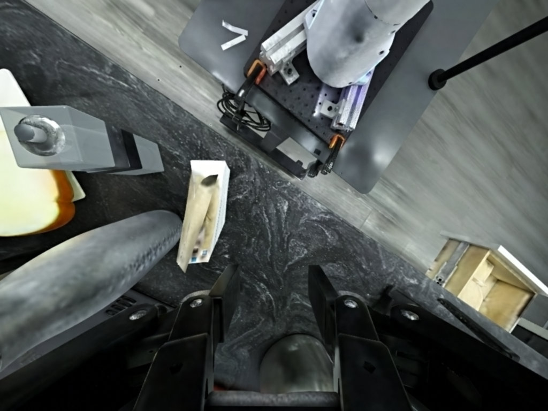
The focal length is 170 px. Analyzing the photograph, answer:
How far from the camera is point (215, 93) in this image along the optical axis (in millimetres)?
1048

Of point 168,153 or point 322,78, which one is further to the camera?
point 322,78

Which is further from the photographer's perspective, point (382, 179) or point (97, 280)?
point (382, 179)

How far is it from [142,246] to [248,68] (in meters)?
0.42

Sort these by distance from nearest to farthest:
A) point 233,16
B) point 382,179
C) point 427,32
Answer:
point 233,16, point 427,32, point 382,179

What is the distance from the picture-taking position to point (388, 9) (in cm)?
22.6

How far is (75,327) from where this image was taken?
207 millimetres

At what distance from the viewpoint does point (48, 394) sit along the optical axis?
0.124 feet

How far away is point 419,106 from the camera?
49.7 cm

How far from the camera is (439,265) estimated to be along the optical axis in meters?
0.65

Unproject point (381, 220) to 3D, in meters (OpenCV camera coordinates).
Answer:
(0.895, 0.127, 1.410)

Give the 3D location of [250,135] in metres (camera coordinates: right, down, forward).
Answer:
(-0.143, -0.429, 1.038)

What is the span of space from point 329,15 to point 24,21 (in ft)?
1.46

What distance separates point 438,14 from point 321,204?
2.095 ft

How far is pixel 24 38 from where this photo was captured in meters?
0.23

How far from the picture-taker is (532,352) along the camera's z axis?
22.57 inches

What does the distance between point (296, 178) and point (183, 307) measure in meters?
1.20
